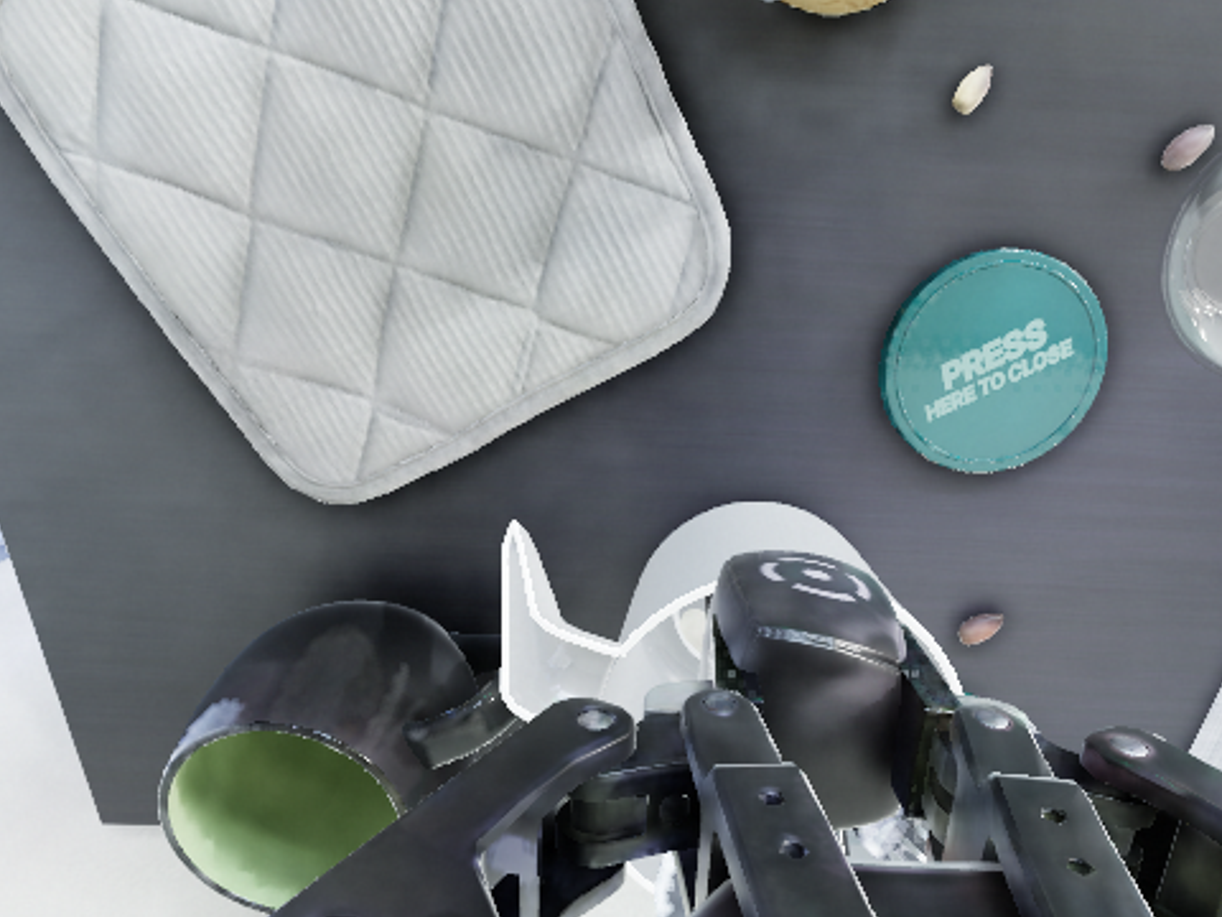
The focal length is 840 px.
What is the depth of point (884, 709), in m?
0.146
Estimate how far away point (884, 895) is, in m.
0.092
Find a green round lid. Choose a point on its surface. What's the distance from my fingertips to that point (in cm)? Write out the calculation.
Where the fingertips would meet: pixel (803, 664), depth ≈ 17.2 cm
Green round lid: pixel (968, 350), depth ≈ 33.0 cm
Forward = object depth - fingertip depth = 33.0 - 17.2 = 15.8 cm
Right of the fingertips ≈ 8.6 cm
Down from the fingertips ≈ -10.6 cm
Total distance = √(forward² + right² + down²) = √(15.8² + 8.6² + (-10.6)²) = 20.9 cm
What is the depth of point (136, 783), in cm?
42.2
